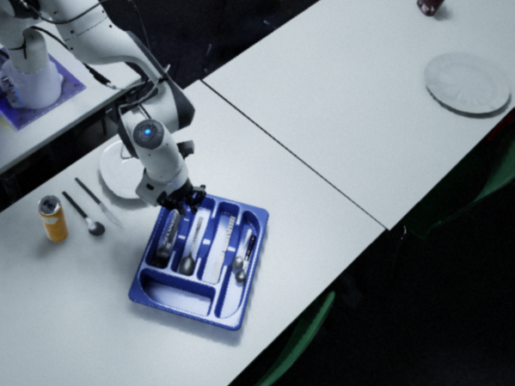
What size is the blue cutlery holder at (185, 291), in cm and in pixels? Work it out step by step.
Actual span ~ 28.2 cm
Edges: (148, 240), (255, 272)
Span in the image = sqrt((255 - 148)**2 + (272 - 240)**2) = 112 px
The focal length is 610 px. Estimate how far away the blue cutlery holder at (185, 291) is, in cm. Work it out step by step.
Distance = focal length * actual span / span in the image = 610 * 28.2 / 112 = 153.6 cm
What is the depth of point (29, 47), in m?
1.692
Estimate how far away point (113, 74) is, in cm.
196.8
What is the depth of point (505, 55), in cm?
205.9
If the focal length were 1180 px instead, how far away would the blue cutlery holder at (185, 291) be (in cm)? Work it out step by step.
Distance = focal length * actual span / span in the image = 1180 * 28.2 / 112 = 297.1 cm
